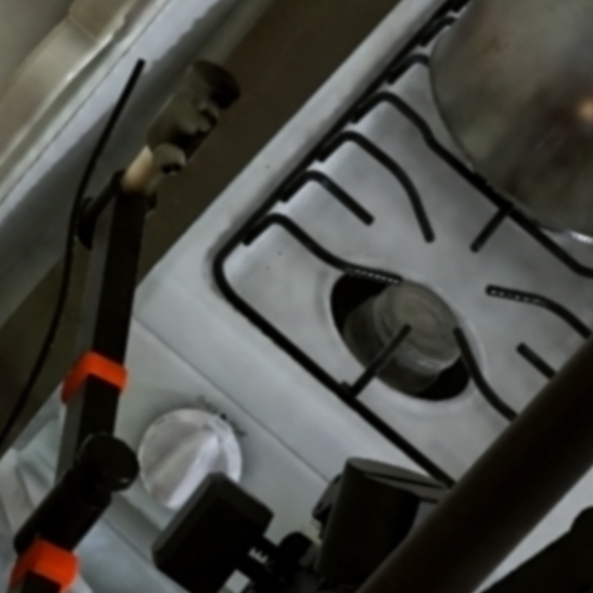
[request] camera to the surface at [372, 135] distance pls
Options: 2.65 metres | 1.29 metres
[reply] 2.65 metres
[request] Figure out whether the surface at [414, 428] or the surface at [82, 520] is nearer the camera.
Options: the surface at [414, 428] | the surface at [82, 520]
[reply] the surface at [82, 520]
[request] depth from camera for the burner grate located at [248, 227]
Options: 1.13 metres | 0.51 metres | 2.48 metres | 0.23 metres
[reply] 2.48 metres
